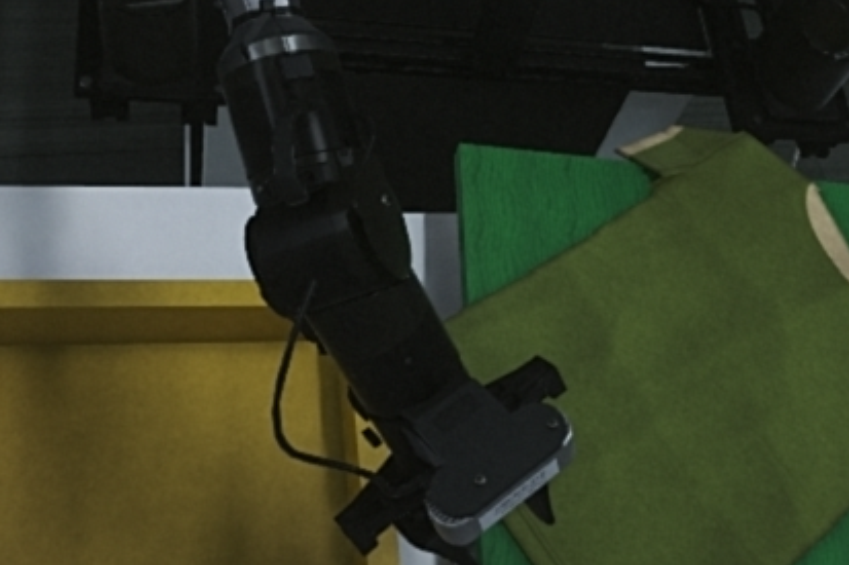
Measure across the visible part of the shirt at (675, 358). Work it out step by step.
True span ≈ 30.4 cm
Edges: (594, 230), (801, 556)
Span in pixels = √((801 - 594)² + (556 - 230)²) = 386 px
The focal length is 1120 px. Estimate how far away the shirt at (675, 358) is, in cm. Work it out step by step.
Distance = focal length × true span / span in pixels = 1120 × 30.4 / 386 = 88.2 cm
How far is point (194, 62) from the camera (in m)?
0.926
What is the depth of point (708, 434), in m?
0.860
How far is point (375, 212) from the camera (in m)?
0.507
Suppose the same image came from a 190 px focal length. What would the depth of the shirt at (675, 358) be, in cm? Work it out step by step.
Distance = focal length × true span / span in pixels = 190 × 30.4 / 386 = 15.0 cm
